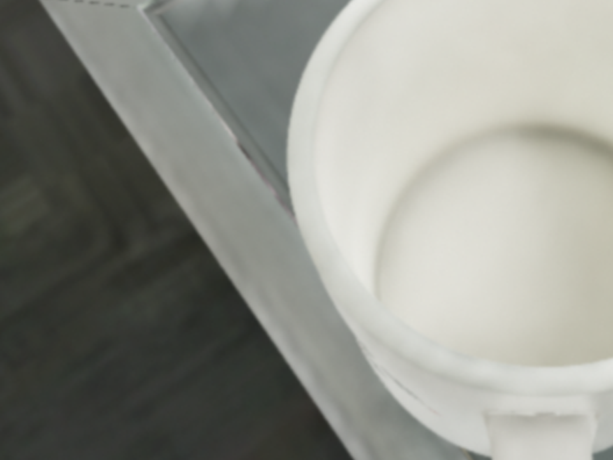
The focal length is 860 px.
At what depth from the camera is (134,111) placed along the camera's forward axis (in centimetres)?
28.3

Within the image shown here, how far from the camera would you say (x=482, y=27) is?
18.6cm

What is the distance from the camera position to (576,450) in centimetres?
13.8

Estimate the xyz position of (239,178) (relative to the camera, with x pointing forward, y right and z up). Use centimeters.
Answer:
(26.8, -1.9, 1.6)

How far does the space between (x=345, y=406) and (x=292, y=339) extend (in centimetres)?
2.4

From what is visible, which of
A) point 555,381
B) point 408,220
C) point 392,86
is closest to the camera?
point 555,381

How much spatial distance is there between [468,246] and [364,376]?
4.5cm

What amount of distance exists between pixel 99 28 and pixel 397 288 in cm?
13.4

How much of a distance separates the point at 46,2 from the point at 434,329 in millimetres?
170

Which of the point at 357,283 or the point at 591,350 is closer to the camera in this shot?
the point at 357,283

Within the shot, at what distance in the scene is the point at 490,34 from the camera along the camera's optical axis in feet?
0.62

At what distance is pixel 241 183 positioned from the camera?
267 millimetres

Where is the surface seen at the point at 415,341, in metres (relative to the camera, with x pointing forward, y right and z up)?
(0.134, 0.017, -0.017)

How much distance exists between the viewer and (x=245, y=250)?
0.26 m

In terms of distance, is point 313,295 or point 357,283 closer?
point 357,283

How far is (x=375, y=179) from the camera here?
8.51 inches

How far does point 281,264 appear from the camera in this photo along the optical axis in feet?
0.84

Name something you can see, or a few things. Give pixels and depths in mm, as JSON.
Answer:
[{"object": "white mug", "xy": [487, 144], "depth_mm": 246}]
